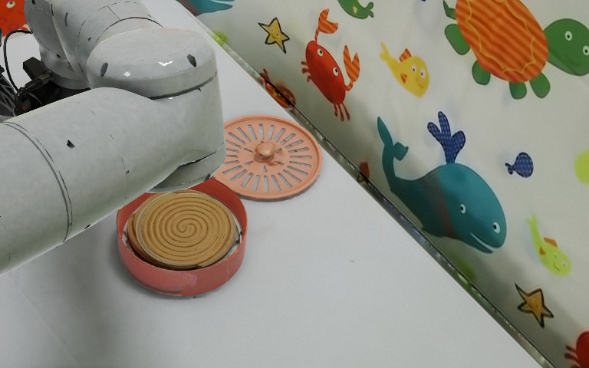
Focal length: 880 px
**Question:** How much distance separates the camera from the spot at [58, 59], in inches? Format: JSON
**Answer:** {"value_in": 37.7}

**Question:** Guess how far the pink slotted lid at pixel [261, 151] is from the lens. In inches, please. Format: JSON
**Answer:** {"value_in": 46.8}

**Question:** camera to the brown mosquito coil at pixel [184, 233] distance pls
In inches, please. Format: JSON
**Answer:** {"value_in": 41.6}

